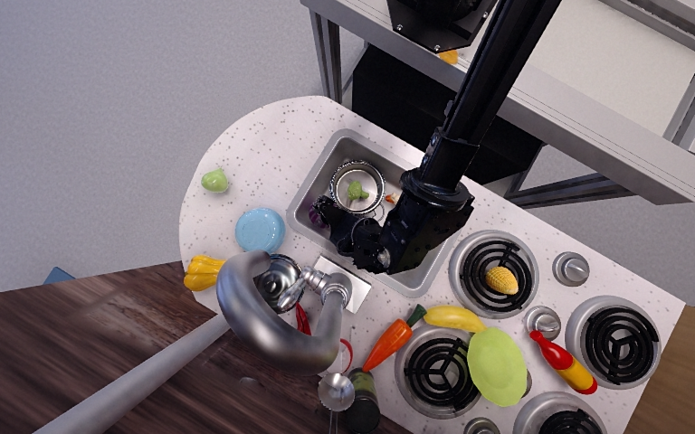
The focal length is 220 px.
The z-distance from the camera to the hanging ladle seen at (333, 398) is 27.9 cm.
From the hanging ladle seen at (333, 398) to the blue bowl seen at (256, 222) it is 25.4 cm.
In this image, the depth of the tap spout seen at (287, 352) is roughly 12.2 cm.
